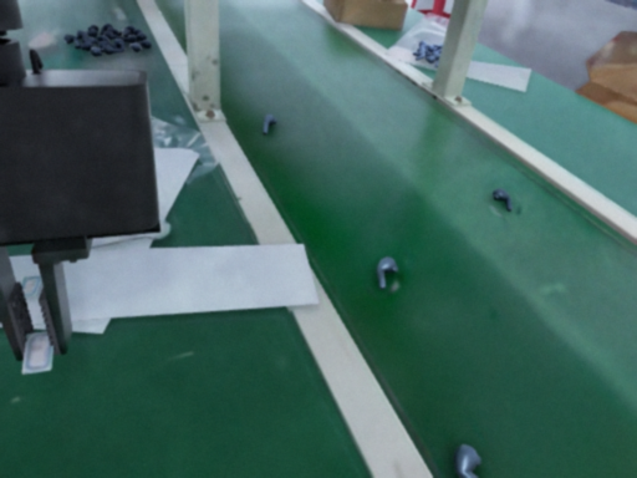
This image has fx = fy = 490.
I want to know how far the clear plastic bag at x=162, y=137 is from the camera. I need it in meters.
0.649
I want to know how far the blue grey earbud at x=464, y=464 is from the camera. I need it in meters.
0.333
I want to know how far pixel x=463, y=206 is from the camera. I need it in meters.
0.618
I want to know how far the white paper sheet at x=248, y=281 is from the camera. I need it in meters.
0.451
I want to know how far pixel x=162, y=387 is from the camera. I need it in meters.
0.362
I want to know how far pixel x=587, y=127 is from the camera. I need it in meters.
0.855
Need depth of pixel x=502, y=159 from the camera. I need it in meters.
0.730
